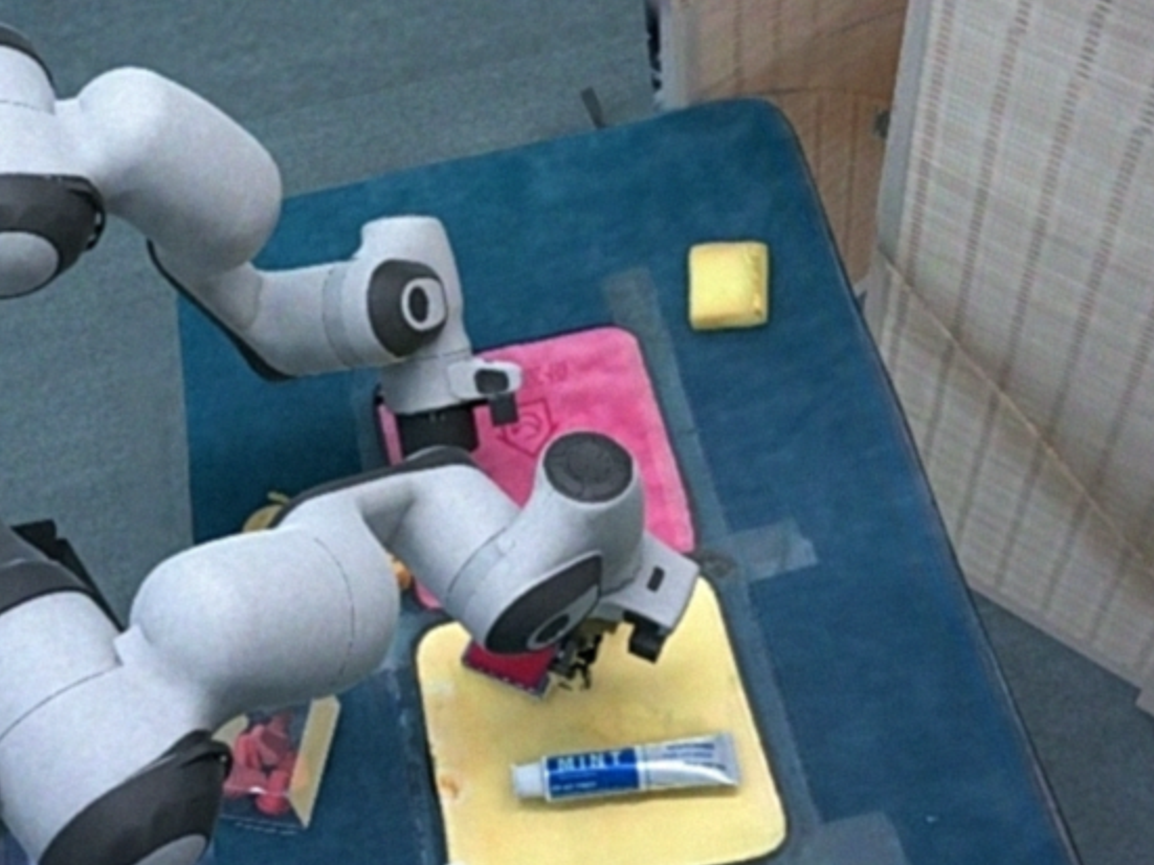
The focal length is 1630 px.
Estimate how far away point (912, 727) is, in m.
1.447
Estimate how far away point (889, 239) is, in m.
1.858
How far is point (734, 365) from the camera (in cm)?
170.5
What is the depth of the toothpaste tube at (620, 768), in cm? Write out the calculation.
Actual size ≈ 17.3 cm
Edge pixels: (540, 776), (737, 757)
Size in the image = √((737 − 540)² + (776 − 757)²) = 198 px
Depth = focal length × actual size / size in the image = 1630 × 17.3 / 198 = 142.4 cm
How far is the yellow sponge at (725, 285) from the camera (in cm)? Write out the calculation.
Actual size ≈ 8.1 cm
Edge pixels: (691, 285), (766, 285)
Size in the image = 766 − 691 = 75 px
Depth = focal length × actual size / size in the image = 1630 × 8.1 / 75 = 176.0 cm
